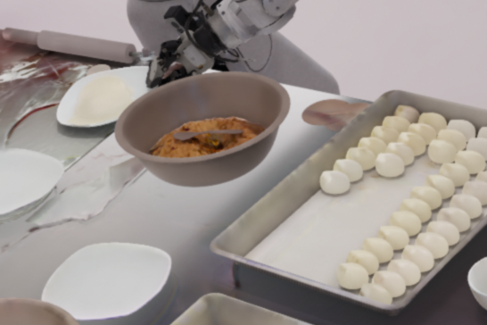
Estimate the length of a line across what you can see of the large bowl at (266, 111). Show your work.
Actual span ≈ 27.2 cm
Edge pixels: (125, 150), (289, 108)
Apparent span = √((289 − 125)² + (150 − 108)²) = 169 px
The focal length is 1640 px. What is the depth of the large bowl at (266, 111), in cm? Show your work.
Depth = focal length × actual span / apparent span = 1640 × 27.2 / 169 = 264.0 cm
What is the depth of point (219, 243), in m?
2.422
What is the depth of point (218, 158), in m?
2.555
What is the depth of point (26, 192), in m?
2.686
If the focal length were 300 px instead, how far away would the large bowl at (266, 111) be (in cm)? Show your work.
Depth = focal length × actual span / apparent span = 300 × 27.2 / 169 = 48.3 cm
